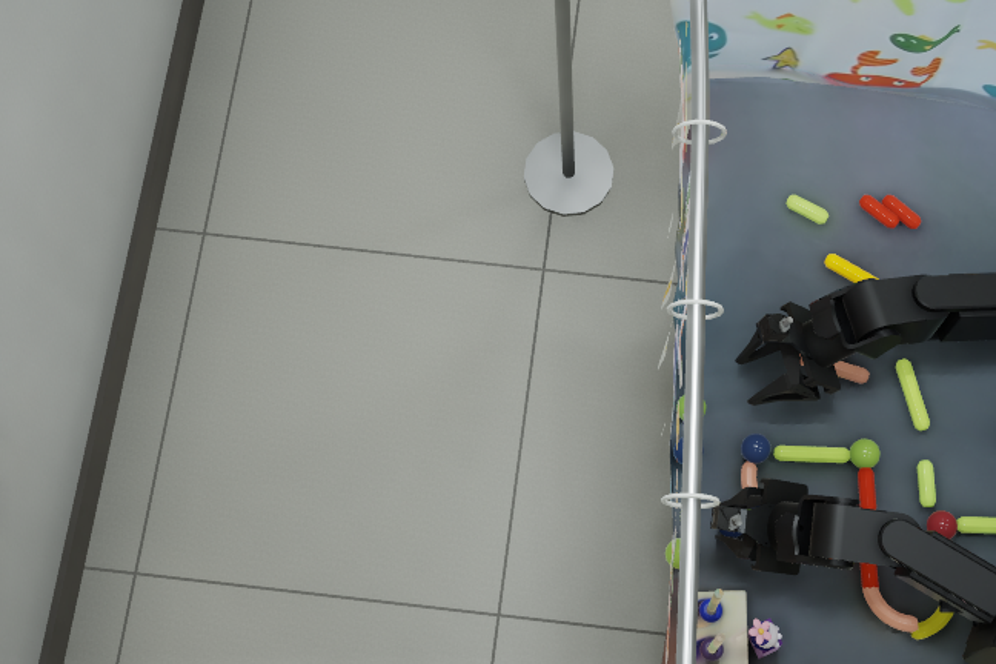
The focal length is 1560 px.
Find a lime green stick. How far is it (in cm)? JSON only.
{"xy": [915, 412], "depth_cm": 185.8}
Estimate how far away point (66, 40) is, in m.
2.28
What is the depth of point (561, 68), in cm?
236.3
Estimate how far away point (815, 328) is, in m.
1.75
